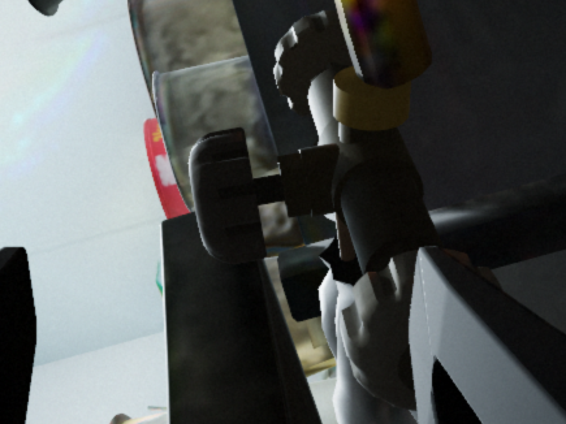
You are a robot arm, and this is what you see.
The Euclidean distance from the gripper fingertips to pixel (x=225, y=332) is 283mm.
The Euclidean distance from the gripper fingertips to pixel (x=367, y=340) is 44mm.
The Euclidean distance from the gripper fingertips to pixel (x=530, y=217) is 370mm.
